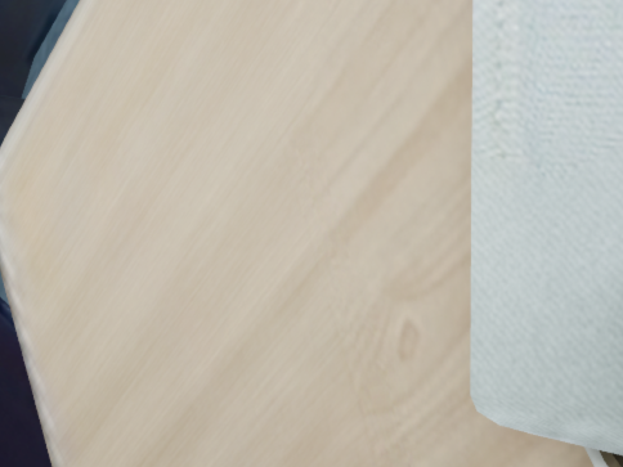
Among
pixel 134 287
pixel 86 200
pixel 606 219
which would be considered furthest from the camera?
pixel 86 200

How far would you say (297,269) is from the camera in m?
0.310

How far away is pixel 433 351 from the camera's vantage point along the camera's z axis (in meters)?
0.268

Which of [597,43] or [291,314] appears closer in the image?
[597,43]

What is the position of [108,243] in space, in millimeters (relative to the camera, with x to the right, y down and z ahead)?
(-67, 3, 391)

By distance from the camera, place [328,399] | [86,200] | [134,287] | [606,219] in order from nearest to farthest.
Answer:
[606,219]
[328,399]
[134,287]
[86,200]

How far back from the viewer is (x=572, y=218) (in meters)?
0.191

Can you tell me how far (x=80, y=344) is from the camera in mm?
400

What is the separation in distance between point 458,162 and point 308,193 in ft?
0.180

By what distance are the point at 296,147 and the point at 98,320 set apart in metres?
0.114

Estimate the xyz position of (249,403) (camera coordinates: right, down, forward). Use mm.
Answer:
(-17, 46, 321)

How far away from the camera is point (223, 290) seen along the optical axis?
336mm

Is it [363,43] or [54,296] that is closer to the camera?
[363,43]

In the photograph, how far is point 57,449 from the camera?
0.406 meters

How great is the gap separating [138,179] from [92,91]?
49mm

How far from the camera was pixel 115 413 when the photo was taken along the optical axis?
1.238ft

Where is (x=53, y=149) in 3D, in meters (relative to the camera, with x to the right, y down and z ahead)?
(-0.094, -0.031, 0.431)

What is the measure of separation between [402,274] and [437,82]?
0.046 meters

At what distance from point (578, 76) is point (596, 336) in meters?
0.042

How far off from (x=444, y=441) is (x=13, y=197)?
9.71 inches

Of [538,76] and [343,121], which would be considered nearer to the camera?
[538,76]

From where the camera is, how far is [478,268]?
20.2 centimetres

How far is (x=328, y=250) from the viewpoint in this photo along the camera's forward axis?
0.986ft
